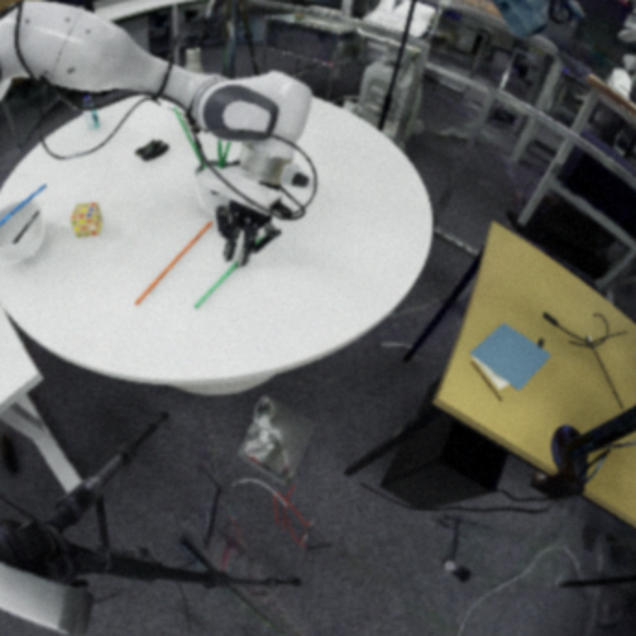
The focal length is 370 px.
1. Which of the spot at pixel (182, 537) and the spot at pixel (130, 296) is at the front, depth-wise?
The spot at pixel (130, 296).
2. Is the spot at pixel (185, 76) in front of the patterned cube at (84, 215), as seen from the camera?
Yes.
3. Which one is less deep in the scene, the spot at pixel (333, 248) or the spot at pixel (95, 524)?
The spot at pixel (333, 248).
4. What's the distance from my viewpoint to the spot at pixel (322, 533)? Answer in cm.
109.8 centimetres.
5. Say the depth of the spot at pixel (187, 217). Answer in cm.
75.3 centimetres.
